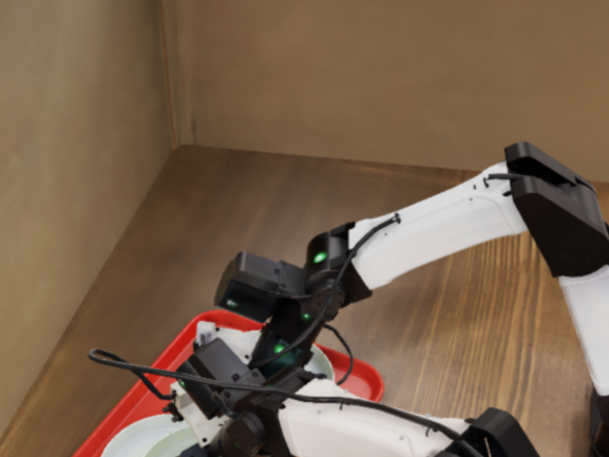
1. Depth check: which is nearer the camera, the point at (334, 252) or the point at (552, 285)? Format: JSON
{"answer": "point at (334, 252)"}
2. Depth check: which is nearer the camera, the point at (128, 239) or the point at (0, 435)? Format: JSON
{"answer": "point at (0, 435)"}
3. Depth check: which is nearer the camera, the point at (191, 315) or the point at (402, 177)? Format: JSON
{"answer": "point at (191, 315)"}
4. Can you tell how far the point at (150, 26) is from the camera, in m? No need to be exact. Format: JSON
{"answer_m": 1.6}
